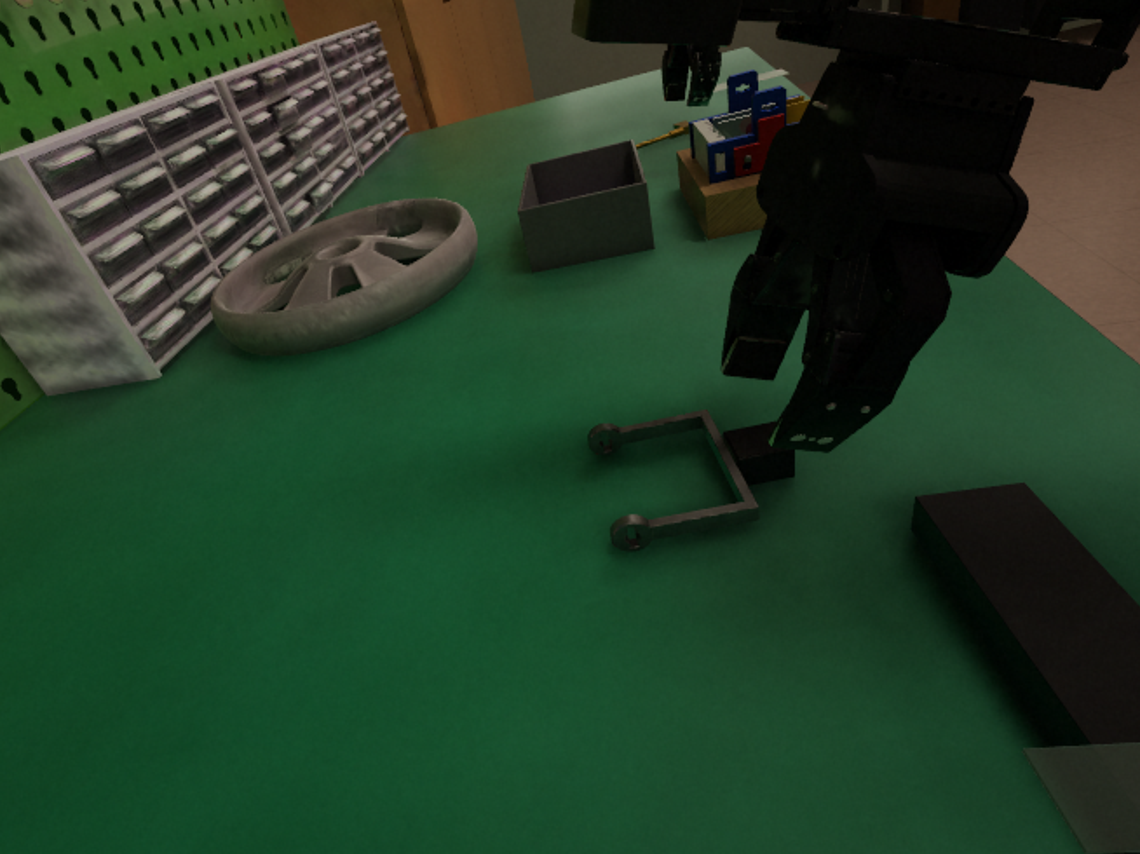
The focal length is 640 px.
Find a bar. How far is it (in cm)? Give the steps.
Position in the image: (1099, 675)
Endpoints: (988, 646), (1105, 570)
Size in the image = √((1105 − 988)² + (646 − 570)²) = 140 px
Real size ≈ 4.6 cm
Depth = focal length × real size ÷ size in the image = 640 × 4.6 ÷ 140 = 21.0 cm
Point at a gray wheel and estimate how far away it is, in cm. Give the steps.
Position in the image: (361, 243)
Endpoints: (215, 322), (477, 235)
Size in the image = √((477 − 215)² + (322 − 235)²) = 276 px
Real size ≈ 26.9 cm
Depth = focal length × real size ÷ size in the image = 640 × 26.9 ÷ 276 = 62.4 cm
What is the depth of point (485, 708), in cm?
26.2
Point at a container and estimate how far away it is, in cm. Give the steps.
Position in the image: (617, 222)
Endpoints: (519, 219), (648, 193)
Size in the image = √((648 − 519)² + (219 − 193)²) = 132 px
Real size ≈ 11.3 cm
Depth = focal length × real size ÷ size in the image = 640 × 11.3 ÷ 132 = 54.8 cm
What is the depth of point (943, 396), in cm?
33.7
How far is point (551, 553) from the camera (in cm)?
32.0
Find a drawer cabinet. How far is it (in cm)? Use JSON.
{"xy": [150, 216], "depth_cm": 65.7}
